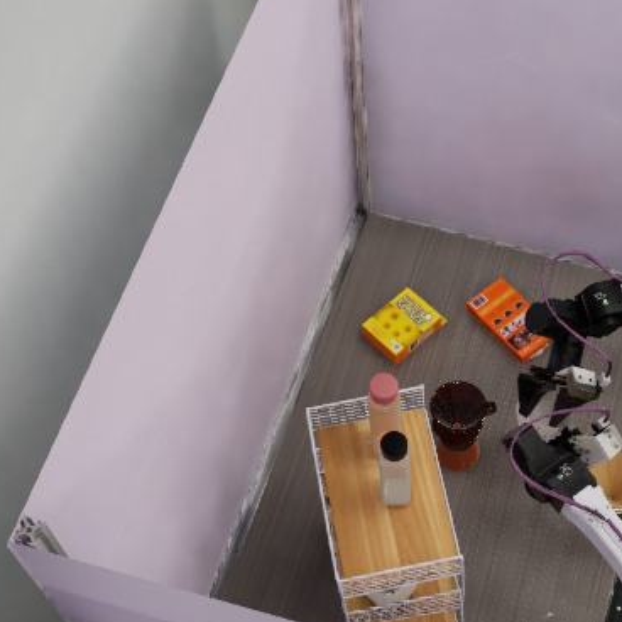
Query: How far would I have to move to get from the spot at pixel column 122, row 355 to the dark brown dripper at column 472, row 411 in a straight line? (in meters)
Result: 0.89
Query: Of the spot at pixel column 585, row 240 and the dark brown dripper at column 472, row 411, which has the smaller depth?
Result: dark brown dripper at column 472, row 411
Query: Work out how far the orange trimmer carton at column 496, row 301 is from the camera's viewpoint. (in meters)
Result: 2.66
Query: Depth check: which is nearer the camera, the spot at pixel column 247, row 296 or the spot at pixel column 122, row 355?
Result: spot at pixel column 122, row 355
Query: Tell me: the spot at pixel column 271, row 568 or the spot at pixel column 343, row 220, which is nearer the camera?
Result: spot at pixel column 271, row 568
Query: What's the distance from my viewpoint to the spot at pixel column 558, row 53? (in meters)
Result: 2.30
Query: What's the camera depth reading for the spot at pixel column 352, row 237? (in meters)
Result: 2.83
